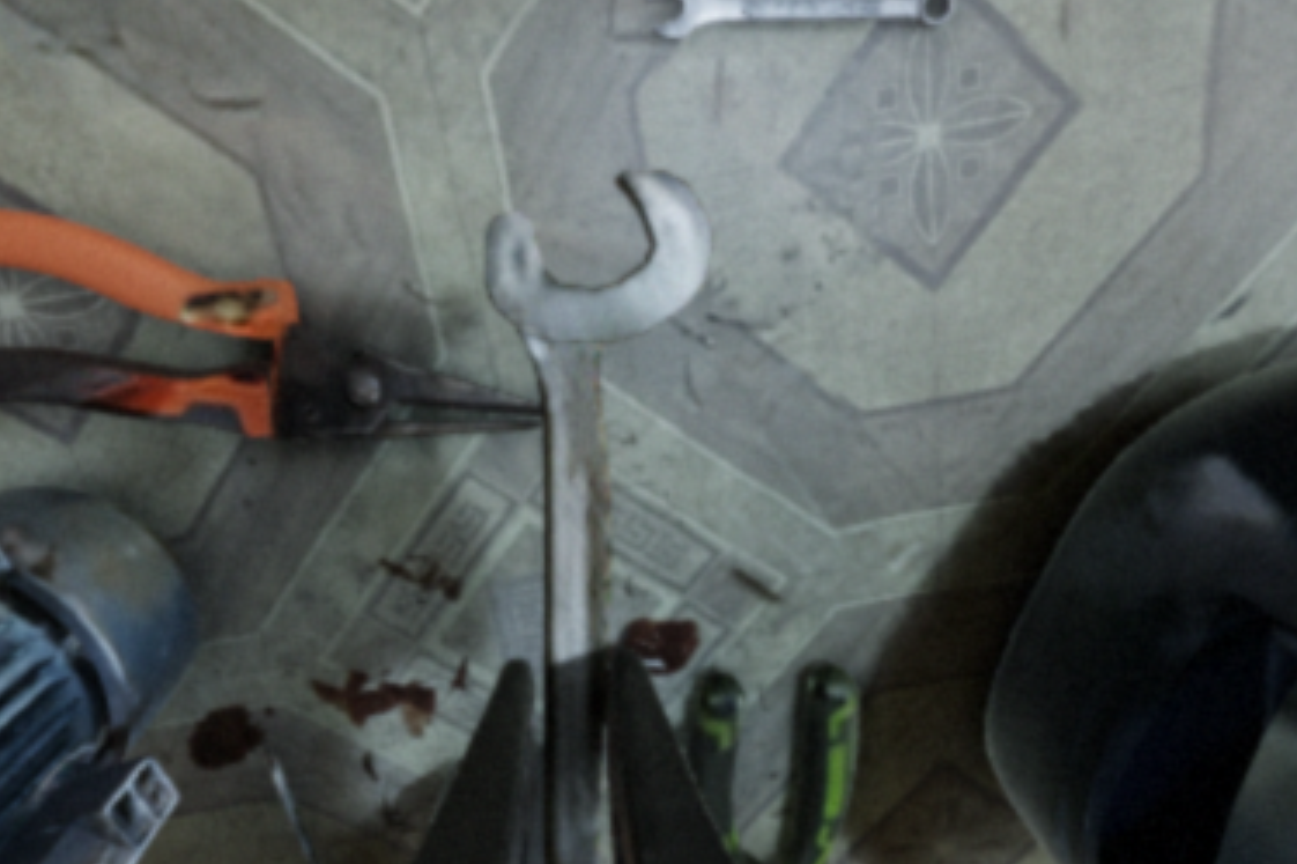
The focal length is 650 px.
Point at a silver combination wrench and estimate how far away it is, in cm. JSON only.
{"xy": [695, 15], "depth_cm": 22.6}
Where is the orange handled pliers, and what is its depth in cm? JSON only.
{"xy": [351, 397], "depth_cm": 24.8}
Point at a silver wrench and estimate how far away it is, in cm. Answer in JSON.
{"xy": [573, 414], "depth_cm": 8.8}
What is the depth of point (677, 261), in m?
0.084
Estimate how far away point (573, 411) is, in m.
0.088
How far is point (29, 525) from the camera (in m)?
0.235
